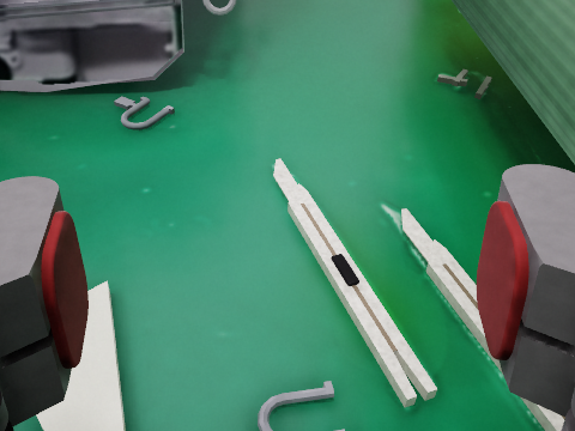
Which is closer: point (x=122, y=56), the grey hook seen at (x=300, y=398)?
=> grey hook seen at (x=300, y=398)
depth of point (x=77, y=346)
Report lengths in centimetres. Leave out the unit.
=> 13.3
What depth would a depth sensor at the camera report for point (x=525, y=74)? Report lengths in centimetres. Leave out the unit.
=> 33.0
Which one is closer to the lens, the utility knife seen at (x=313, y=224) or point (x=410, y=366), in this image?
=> point (x=410, y=366)
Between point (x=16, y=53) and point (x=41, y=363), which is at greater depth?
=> point (x=16, y=53)
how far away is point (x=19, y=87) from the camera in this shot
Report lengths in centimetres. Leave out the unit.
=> 40.9
